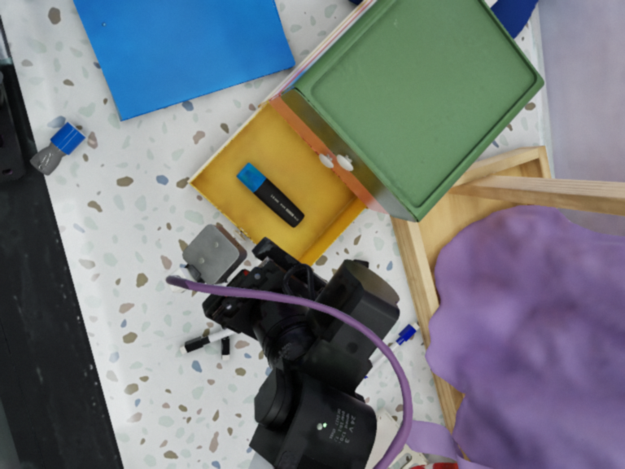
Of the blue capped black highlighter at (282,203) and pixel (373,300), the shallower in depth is pixel (373,300).
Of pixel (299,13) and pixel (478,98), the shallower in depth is pixel (478,98).
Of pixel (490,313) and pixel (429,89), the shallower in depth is pixel (429,89).
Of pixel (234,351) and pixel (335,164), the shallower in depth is pixel (335,164).
